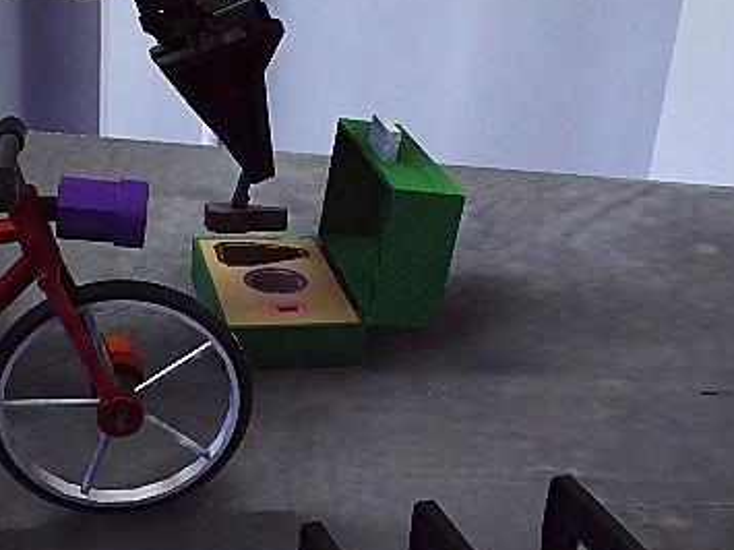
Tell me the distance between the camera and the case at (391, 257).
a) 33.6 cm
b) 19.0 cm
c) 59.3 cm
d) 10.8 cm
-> c) 59.3 cm
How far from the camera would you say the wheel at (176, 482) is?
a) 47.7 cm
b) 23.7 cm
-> a) 47.7 cm
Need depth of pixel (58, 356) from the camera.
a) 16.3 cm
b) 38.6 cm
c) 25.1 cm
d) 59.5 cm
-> d) 59.5 cm
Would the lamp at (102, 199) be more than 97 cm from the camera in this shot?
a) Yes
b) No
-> b) No
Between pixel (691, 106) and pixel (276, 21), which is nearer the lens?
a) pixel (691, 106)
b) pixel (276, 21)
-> b) pixel (276, 21)
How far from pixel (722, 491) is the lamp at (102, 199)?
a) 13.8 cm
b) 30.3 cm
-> b) 30.3 cm
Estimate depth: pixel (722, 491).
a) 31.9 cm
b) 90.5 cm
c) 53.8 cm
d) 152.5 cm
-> c) 53.8 cm
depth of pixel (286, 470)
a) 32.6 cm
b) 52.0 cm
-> b) 52.0 cm
